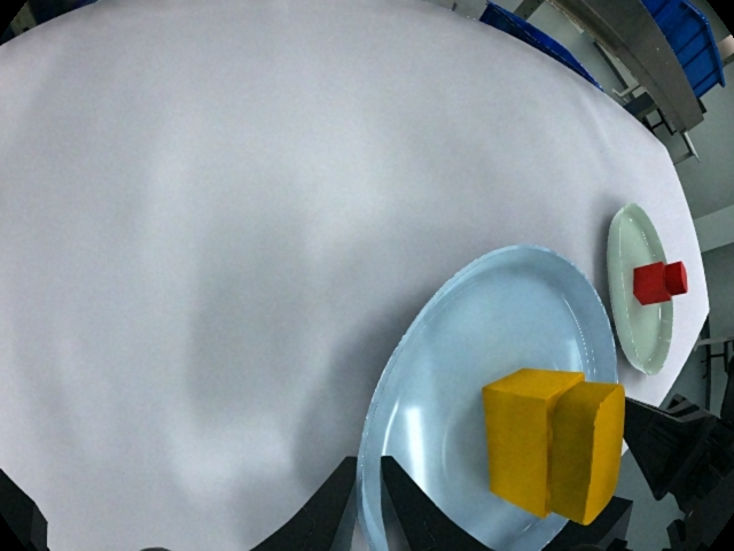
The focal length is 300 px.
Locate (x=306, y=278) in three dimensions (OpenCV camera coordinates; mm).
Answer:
(-26, 1, 130)

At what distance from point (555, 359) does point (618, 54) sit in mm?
488

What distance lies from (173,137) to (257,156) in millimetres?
48

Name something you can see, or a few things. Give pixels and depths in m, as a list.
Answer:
- green plate [655,320]: 0.236 m
- red block [647,278]: 0.206 m
- yellow block [567,413]: 0.083 m

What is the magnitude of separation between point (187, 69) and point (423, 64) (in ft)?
0.544

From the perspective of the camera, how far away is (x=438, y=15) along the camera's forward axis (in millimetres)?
218

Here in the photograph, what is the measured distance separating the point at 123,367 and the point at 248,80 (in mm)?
162

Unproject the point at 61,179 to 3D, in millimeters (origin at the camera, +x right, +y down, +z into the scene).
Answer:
(-163, -51, 95)

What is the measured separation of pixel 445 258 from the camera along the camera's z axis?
155mm

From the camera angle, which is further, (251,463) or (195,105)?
(195,105)

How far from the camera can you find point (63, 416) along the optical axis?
0.077 m

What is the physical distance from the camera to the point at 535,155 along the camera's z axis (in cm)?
20.6

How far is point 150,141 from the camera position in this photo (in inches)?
4.56

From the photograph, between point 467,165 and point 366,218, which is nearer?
point 366,218

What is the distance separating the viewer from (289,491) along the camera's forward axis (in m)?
0.107

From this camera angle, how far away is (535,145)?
0.210 meters

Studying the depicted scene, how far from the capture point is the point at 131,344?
0.099m

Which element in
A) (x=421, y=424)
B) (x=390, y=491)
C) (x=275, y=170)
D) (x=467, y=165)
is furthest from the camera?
(x=467, y=165)
